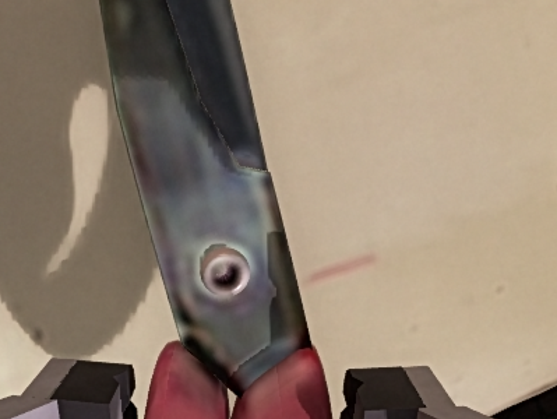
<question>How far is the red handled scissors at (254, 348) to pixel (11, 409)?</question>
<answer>4.0 centimeters.</answer>
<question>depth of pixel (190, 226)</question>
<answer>8.2 centimeters.</answer>
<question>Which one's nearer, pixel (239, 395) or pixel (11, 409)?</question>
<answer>Pixel (11, 409).</answer>
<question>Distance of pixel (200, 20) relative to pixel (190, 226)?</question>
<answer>3.3 centimeters.</answer>
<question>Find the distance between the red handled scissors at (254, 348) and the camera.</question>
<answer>8.5 centimeters.</answer>
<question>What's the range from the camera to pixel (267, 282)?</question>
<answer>8.4 centimeters.</answer>
